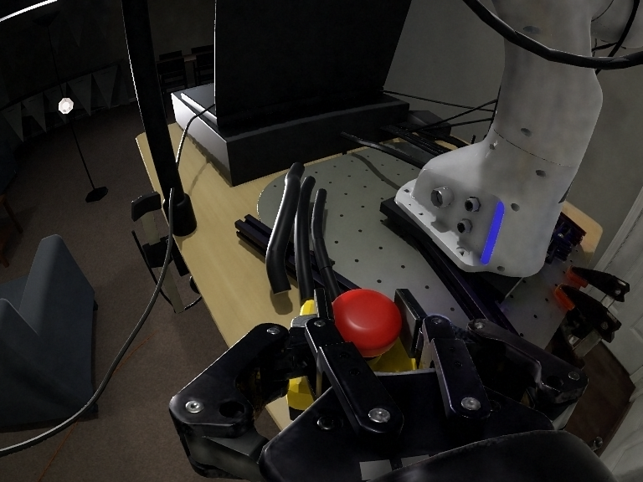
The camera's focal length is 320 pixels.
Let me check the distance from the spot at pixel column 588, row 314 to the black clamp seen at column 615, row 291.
8.6 cm.
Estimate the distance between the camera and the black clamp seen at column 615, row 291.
31.3 cm.
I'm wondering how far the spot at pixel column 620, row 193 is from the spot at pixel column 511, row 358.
184.7 cm.
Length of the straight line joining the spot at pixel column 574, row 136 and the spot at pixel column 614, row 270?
178.7 cm.
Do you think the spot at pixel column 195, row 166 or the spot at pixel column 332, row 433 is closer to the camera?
The spot at pixel column 332, row 433.
